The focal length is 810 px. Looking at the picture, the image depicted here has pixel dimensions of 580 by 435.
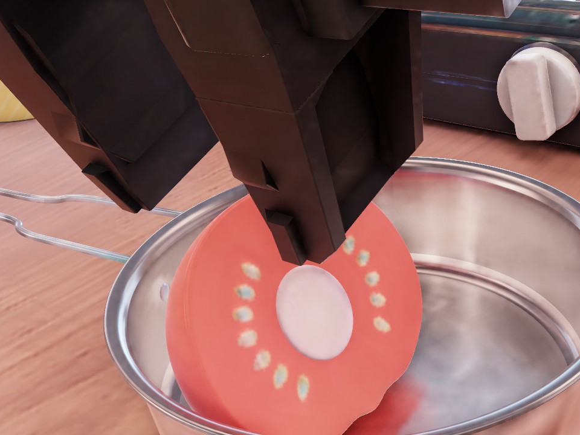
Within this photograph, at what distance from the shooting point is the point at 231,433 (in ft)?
0.397

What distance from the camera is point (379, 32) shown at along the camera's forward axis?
0.100 m

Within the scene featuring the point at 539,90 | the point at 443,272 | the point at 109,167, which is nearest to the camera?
the point at 109,167

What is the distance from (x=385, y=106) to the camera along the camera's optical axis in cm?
10.8

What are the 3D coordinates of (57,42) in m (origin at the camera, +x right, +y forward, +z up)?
(-0.031, 0.108, 0.023)

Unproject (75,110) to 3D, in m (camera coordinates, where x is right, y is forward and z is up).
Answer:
(-0.030, 0.112, 0.015)

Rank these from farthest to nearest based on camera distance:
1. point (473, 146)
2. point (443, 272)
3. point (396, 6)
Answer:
point (473, 146), point (443, 272), point (396, 6)

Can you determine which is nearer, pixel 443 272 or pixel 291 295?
pixel 291 295

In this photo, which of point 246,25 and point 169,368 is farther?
point 169,368

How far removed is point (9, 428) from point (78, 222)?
94 millimetres

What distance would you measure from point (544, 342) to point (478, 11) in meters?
0.120

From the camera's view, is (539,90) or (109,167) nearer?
(109,167)

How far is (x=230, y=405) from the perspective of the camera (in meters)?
0.134

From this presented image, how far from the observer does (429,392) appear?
0.165 metres

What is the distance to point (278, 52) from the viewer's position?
0.078 metres

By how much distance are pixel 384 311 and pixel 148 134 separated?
65mm

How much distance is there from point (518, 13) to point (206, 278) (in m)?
0.164

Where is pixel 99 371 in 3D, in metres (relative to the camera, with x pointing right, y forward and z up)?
(-0.044, 0.189, -0.036)

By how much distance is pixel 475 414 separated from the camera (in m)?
0.158

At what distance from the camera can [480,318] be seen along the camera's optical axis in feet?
0.606

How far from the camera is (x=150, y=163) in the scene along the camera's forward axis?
12.4 cm

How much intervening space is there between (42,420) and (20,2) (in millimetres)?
103

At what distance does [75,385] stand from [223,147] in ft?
0.357
